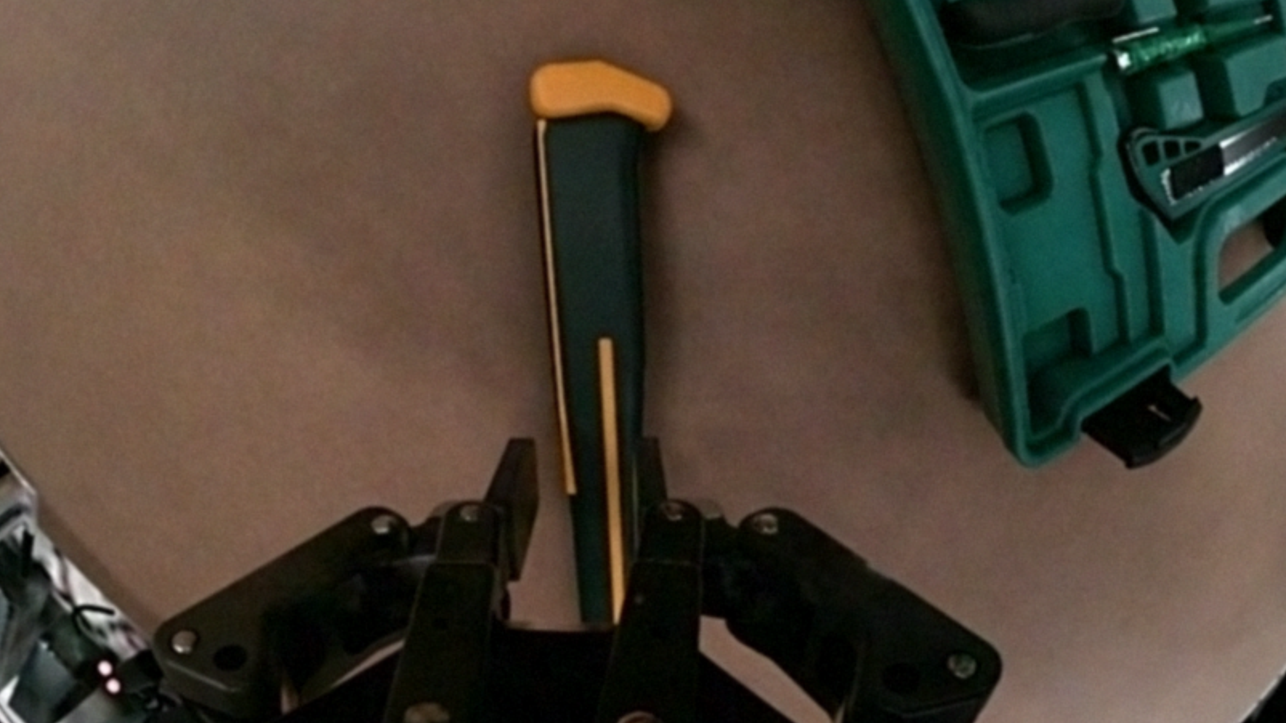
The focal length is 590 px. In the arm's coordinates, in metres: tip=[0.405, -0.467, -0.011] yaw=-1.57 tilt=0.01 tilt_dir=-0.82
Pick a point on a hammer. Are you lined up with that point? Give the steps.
Hammer: at (573, 230)
Where the gripper would land: (589, 437)
Error right in the image ≈ -0.003 m
Error up in the image ≈ 0.063 m
Image right, in the arm's axes = (cos(yaw), sin(yaw)) = (cos(-1.57), sin(-1.57)) = (0.001, -1.000)
Image up, in the arm's axes = (-sin(yaw), cos(yaw)) = (1.000, 0.001)
Move = error right * image right + error up * image up = -0.003 * (0.001, -1.000) + 0.063 * (1.000, 0.001) = (0.063, 0.003) m
Target = tip + move = (0.405, -0.467) + (0.063, 0.003) = (0.468, -0.464) m
Distance to move = sqrt(0.063^2 + 0.003^2) = 0.063 m
Lined up (within 0.02 m)? 0.063 >= 0.02, so no
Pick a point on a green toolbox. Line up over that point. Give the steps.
Green toolbox: at (1152, 48)
Where the gripper would land: (589, 437)
Error right in the image ≈ 0.201 m
Error up in the image ≈ 0.137 m
Image right, in the arm's axes = (cos(yaw), sin(yaw)) = (cos(-1.57), sin(-1.57)) = (0.001, -1.000)
Image up, in the arm's axes = (-sin(yaw), cos(yaw)) = (1.000, 0.001)
Move = error right * image right + error up * image up = 0.201 * (0.001, -1.000) + 0.137 * (1.000, 0.001) = (0.137, -0.201) m
Target = tip + move = (0.405, -0.467) + (0.137, -0.201) = (0.542, -0.668) m
Distance to move = sqrt(0.137^2 + (-0.201)^2) = 0.243 m
Lined up before moving (within 0.02 m)? 0.243 >= 0.02, so no
